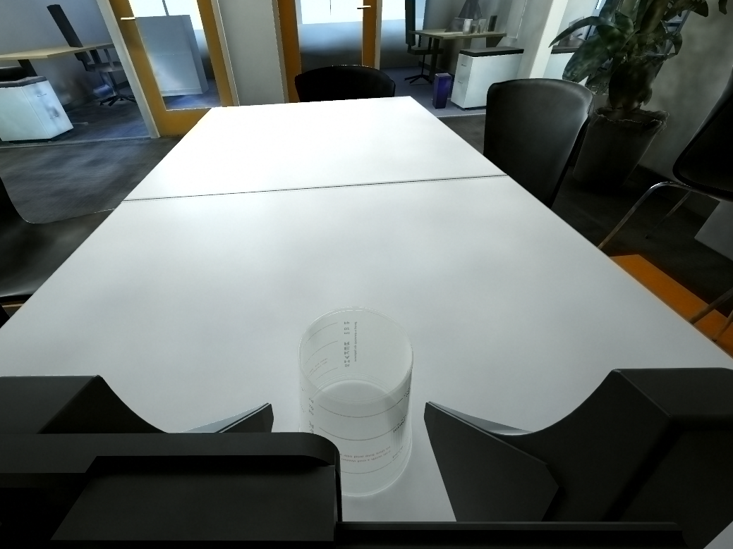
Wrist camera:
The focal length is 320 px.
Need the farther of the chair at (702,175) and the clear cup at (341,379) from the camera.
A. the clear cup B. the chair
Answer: B
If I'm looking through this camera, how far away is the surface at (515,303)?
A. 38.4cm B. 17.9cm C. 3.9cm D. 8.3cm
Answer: A
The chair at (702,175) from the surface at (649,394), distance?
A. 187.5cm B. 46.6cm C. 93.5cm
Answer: A
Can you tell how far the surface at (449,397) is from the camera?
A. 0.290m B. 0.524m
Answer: A
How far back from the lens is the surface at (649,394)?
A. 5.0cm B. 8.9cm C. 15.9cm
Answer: A
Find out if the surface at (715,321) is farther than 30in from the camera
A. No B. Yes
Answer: B
